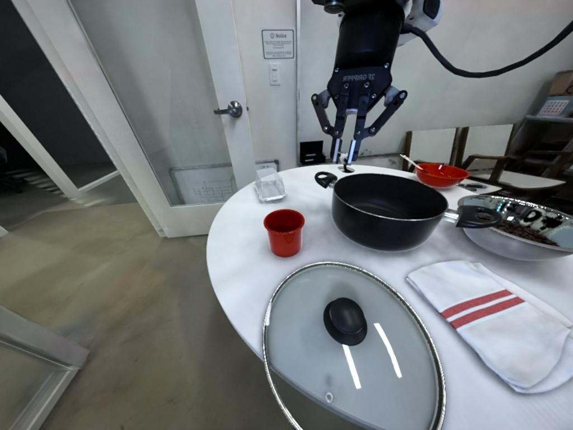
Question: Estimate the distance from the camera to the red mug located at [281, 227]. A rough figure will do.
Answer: Maybe 0.43 m.

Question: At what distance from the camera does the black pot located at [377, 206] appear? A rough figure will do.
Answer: Close to 0.54 m.

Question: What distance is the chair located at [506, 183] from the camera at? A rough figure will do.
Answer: Close to 1.31 m.

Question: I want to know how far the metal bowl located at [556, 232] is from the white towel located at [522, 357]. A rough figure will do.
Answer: Roughly 0.33 m in a straight line.

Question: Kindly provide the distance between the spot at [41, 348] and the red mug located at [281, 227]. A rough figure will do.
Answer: That's roughly 1.14 m.

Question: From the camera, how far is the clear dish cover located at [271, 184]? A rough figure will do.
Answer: 0.57 m.

